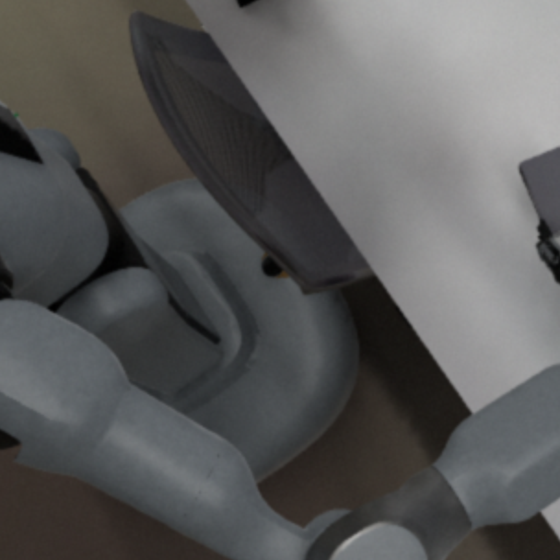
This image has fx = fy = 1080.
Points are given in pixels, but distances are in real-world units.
Point (255, 387) lies at a distance from point (380, 102) of about 0.66 m.
Point (380, 102) appears at a camera distance of 1.46 m.
Point (102, 406) lies at a distance from point (269, 280) of about 1.05 m.
The segment joining point (290, 116) and point (503, 542) has a length of 1.00 m.
Point (255, 387) appears at a camera distance of 1.93 m.
In this image, the depth of point (350, 118) is roughly 1.47 m.
Point (269, 280) has a depth from the camera of 1.95 m.
